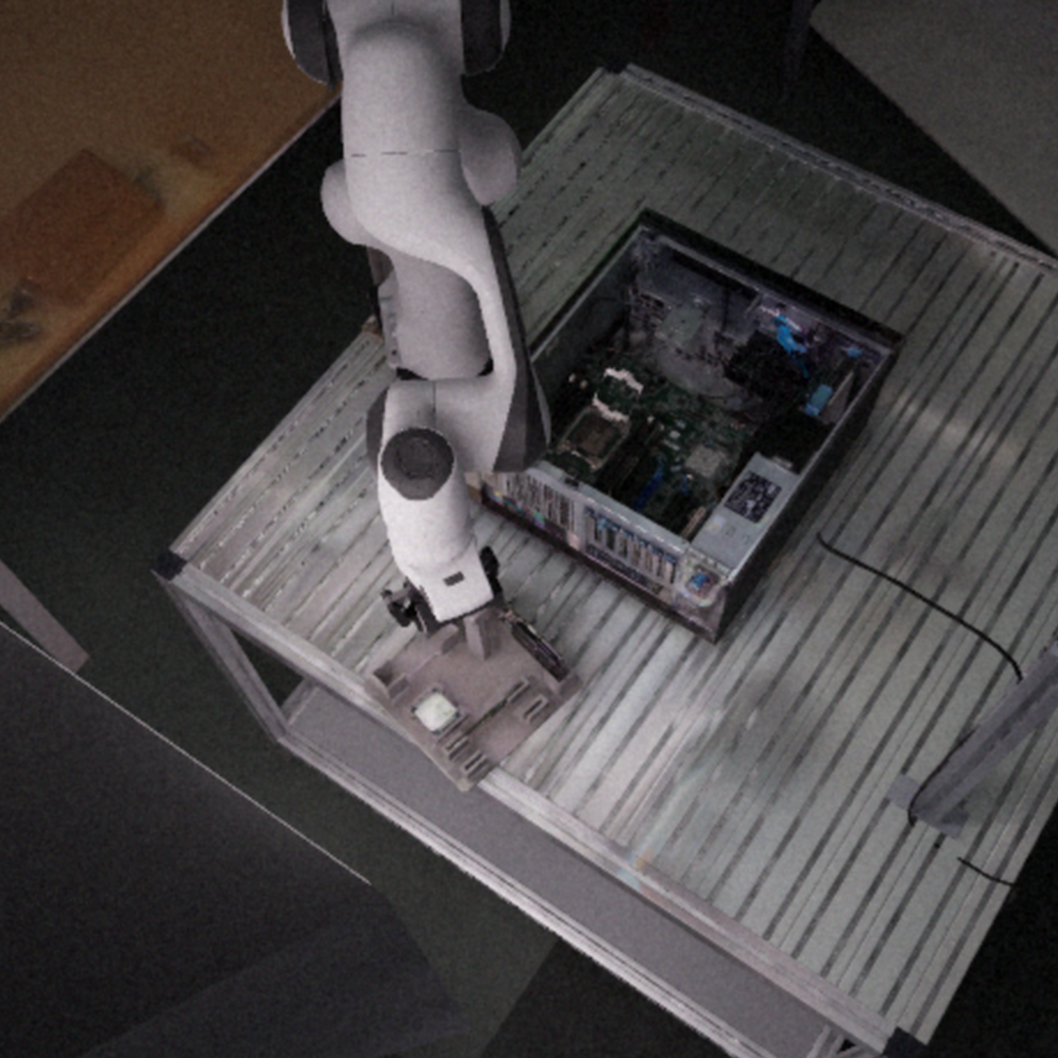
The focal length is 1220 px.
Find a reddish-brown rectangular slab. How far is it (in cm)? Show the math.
Pixel: (65, 208)
Edge pixels: (13, 270), (121, 172)
Apparent size = √((121 - 13)² + (270 - 172)²) = 146 px
Real size ≈ 25.9 cm
Depth = focal length · real size / apparent size = 1220 · 25.9 / 146 = 216.4 cm
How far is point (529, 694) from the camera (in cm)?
162.0
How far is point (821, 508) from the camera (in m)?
1.746
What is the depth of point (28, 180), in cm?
212.0
